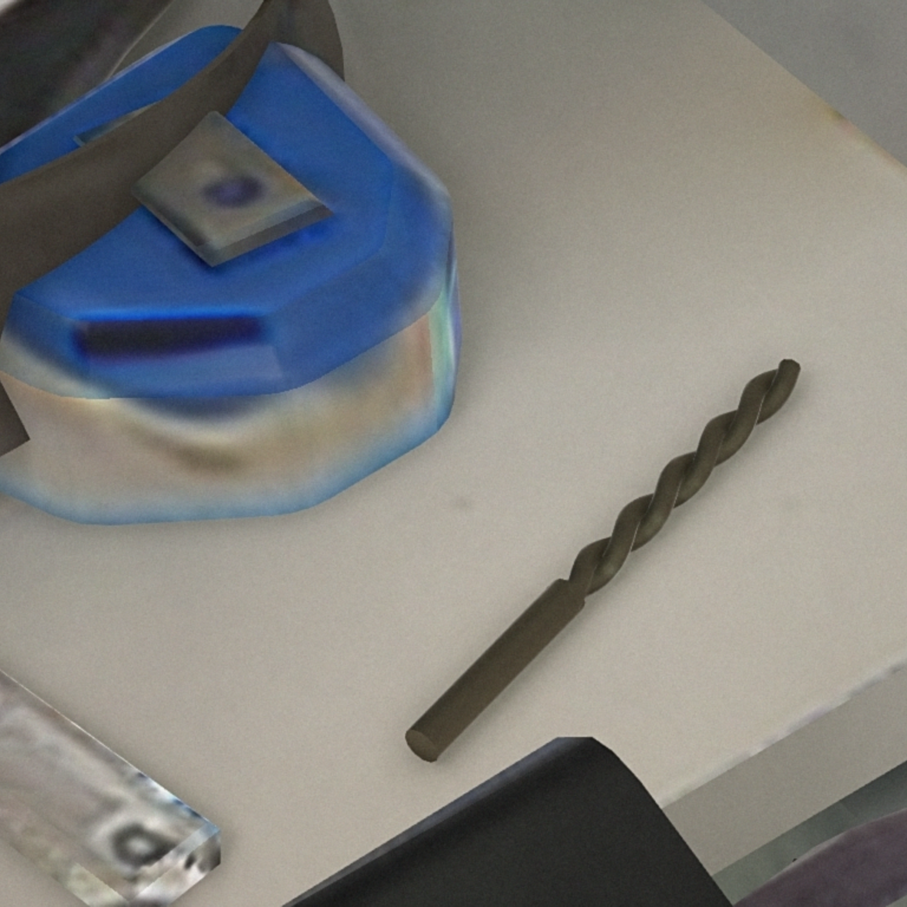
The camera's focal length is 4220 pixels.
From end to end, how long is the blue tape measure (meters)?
0.067 m
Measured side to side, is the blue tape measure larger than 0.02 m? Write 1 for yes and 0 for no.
1
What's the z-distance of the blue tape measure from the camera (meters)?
0.545 m
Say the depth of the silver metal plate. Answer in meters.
0.509 m
